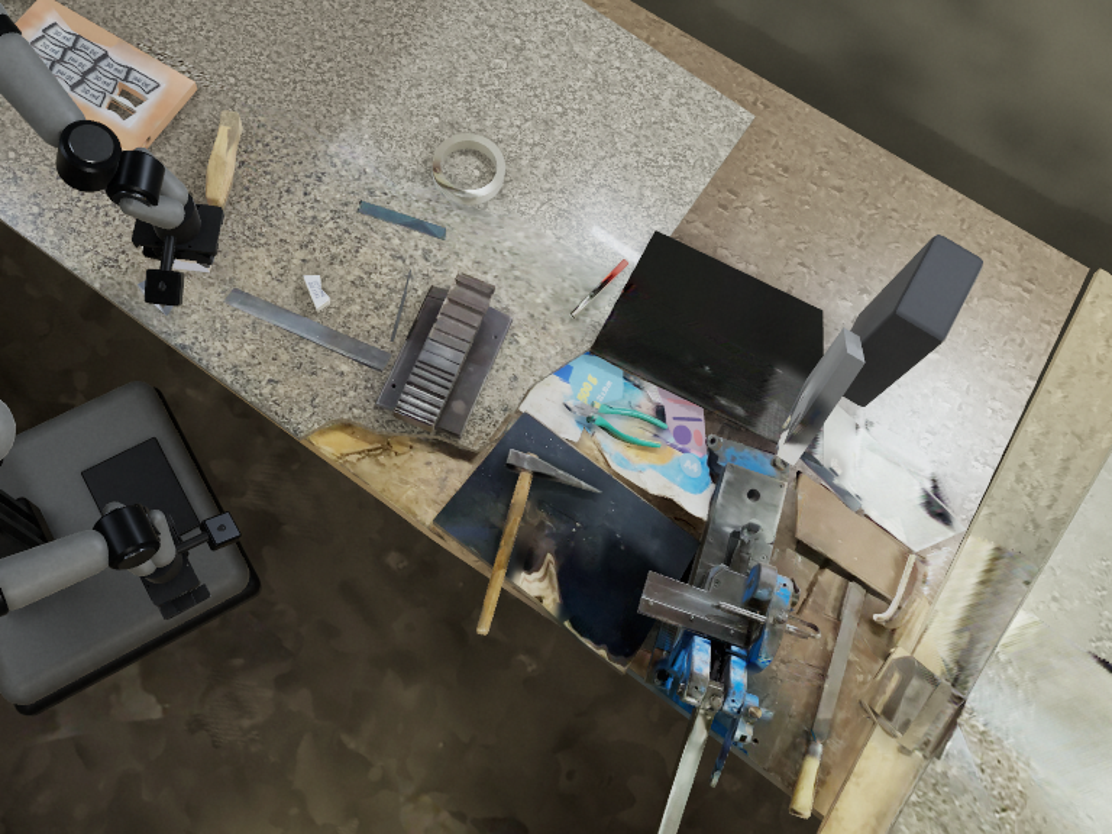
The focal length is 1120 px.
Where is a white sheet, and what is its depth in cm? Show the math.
Pixel: (885, 487)
Edges: (823, 430), (938, 541)
Size in pixels = sqrt((938 - 823)**2 + (541 - 430)**2) = 160 px
Actual size ~ 21.9 cm
Distance = focal length * actual size / size in pixels = 1120 * 21.9 / 160 = 153.3 cm
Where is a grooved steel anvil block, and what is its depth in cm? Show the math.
Pixel: (437, 390)
Edges: (406, 335), (490, 371)
Size in pixels = sqrt((490 - 406)**2 + (371 - 335)**2) = 91 px
Actual size ~ 12.6 cm
Distance = focal length * actual size / size in pixels = 1120 * 12.6 / 91 = 155.1 cm
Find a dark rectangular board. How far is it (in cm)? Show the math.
Pixel: (591, 545)
Edges: (528, 597), (618, 479)
Size in pixels = sqrt((618 - 528)**2 + (597 - 479)**2) = 148 px
Actual size ~ 20.1 cm
Distance = focal length * actual size / size in pixels = 1120 * 20.1 / 148 = 152.1 cm
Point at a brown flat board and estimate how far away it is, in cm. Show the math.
Pixel: (820, 510)
Edges: (795, 501), (900, 581)
Size in pixels = sqrt((900 - 795)**2 + (581 - 501)**2) = 132 px
Actual size ~ 17.9 cm
Distance = focal length * actual size / size in pixels = 1120 * 17.9 / 132 = 151.9 cm
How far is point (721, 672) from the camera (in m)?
1.40
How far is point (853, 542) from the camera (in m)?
1.54
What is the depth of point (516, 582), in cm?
145.0
